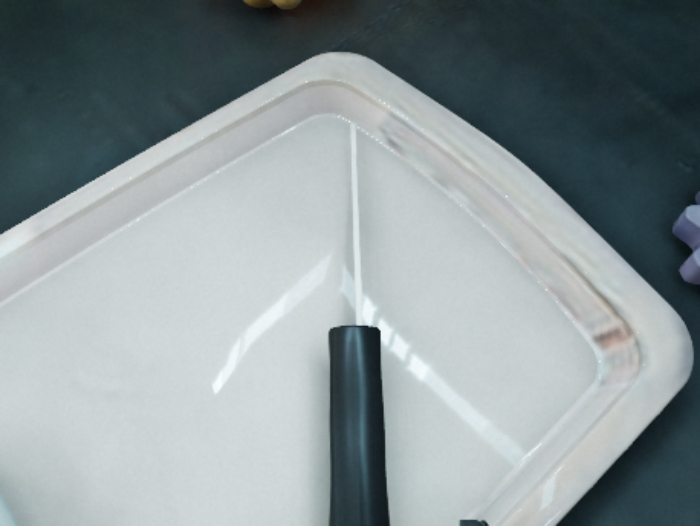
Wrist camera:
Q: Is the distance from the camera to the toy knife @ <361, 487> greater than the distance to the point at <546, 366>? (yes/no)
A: No
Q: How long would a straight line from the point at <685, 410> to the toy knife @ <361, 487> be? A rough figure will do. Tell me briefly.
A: Somewhere around 0.09 m.
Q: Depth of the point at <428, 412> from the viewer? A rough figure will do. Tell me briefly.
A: The depth is 0.17 m.
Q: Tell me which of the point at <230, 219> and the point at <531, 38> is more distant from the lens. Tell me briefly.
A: the point at <531, 38>
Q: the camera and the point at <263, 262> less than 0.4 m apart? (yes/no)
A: Yes
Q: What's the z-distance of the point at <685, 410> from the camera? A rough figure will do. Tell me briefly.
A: The point at <685, 410> sits about 0.18 m away.
